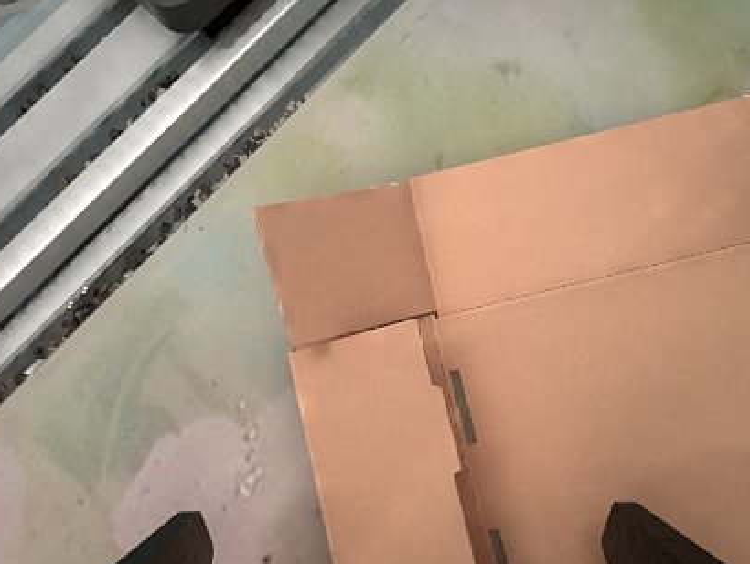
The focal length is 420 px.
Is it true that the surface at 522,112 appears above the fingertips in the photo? Yes.
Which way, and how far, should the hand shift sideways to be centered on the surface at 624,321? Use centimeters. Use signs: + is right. 6.5
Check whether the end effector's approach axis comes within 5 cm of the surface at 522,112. No.
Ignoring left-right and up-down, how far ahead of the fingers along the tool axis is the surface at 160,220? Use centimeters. 9.1
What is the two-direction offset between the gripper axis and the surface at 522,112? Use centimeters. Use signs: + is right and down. [3.9, -8.2]
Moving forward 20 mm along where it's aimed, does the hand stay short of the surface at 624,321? Yes.
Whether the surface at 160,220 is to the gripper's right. No.
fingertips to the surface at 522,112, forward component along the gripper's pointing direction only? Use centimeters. 8.9
